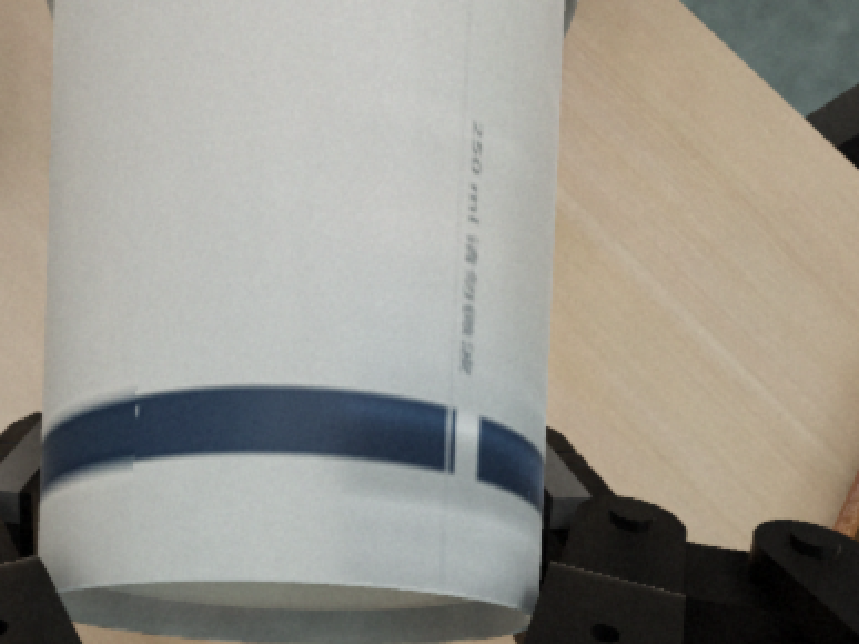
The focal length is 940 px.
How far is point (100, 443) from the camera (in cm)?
8.9
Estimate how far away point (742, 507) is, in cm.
38.2
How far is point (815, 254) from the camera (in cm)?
44.4
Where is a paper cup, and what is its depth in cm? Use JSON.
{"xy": [314, 136], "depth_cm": 9.4}
